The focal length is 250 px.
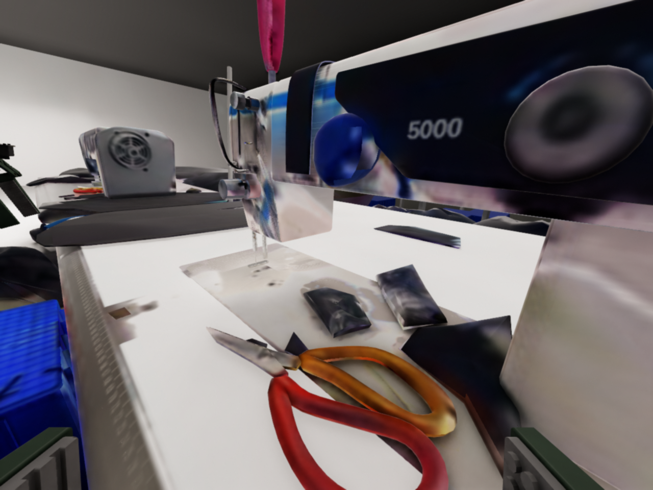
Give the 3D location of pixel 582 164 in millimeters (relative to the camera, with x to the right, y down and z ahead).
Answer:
(96, -30, 93)

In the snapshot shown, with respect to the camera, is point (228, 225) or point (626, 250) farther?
point (228, 225)

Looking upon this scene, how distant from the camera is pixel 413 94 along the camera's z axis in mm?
134

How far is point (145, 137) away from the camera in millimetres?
770

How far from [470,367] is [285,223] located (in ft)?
0.715

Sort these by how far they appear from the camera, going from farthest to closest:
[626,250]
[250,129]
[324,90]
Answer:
1. [250,129]
2. [324,90]
3. [626,250]

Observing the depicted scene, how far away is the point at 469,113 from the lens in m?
0.118

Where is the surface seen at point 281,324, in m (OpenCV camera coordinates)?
(-0.045, 0.079, 0.246)

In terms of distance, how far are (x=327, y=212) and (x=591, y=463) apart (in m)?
0.292

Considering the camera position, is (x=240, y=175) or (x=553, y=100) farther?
(x=240, y=175)

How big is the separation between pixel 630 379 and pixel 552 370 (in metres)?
0.028

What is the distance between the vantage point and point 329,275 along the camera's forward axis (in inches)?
14.13

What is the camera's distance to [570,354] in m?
0.130

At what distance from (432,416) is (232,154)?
0.323m

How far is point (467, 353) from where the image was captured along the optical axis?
192 mm

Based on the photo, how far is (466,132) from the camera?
0.120 m

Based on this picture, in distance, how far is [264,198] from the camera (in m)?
0.282

